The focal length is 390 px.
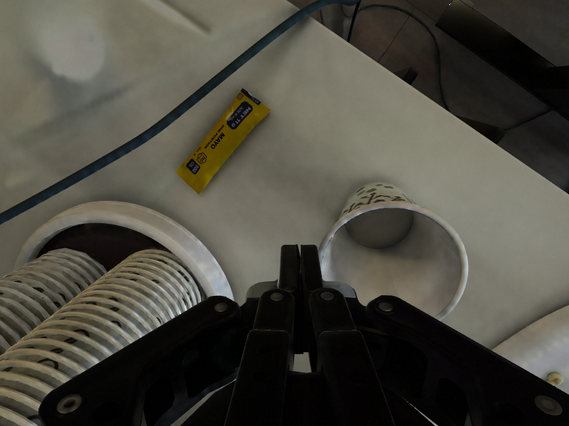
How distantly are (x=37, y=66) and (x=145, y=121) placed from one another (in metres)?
0.106

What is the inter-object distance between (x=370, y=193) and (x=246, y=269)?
15.6 cm

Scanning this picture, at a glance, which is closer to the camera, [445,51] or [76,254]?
[76,254]

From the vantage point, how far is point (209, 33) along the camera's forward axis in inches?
12.39

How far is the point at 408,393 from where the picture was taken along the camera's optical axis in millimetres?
119

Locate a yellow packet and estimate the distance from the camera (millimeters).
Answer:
(239,127), 326 millimeters

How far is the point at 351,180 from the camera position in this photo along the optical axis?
0.332 meters

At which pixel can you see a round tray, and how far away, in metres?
[112,233], 0.358 metres

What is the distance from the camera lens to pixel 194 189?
1.157 feet

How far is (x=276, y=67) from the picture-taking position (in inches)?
12.36

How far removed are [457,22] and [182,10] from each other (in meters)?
0.830

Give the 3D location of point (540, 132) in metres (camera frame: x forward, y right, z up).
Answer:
(1.074, 0.713, 0.224)

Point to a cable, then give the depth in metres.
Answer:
(230, 70), 0.267 metres

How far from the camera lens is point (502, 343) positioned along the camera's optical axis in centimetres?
35.1

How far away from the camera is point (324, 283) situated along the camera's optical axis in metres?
0.145

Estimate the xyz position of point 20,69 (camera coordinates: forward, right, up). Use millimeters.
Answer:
(351, -236, 128)

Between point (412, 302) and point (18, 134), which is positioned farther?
point (18, 134)

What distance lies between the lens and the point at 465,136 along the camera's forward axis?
306 millimetres

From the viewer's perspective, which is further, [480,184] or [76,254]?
[76,254]

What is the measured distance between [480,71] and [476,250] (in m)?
0.911
